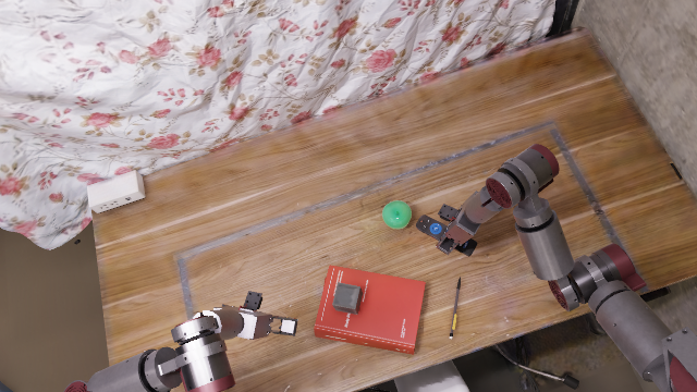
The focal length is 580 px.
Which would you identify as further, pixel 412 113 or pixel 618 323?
pixel 412 113

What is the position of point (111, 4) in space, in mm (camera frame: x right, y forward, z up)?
(-432, 1065, 349)

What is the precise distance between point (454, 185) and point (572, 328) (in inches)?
39.25

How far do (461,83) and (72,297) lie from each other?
6.084 ft

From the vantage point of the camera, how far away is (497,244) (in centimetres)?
143.1

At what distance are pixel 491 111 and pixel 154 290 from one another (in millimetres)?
1008

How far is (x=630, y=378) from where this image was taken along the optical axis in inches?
81.28

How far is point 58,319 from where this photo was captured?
7.982ft

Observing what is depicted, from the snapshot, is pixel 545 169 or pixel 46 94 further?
pixel 46 94

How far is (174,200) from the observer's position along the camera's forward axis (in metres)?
1.596

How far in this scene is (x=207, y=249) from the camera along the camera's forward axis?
152.4cm

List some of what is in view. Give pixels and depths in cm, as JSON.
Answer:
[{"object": "white power outlet box", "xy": [111, 191], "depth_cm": 158.0}, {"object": "tv remote", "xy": [427, 221], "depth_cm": 131.3}, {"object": "small grey block", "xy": [346, 299], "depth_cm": 132.7}, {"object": "red book", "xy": [388, 330], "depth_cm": 134.1}]

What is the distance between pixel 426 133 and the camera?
62.31 inches

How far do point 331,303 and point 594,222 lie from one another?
2.187ft

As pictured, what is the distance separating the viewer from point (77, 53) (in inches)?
44.72

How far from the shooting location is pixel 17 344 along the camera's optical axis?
2410 millimetres

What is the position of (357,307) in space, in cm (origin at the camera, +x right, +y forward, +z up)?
(2.1, 134.4, -25.7)

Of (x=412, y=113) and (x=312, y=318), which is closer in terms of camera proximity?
(x=312, y=318)
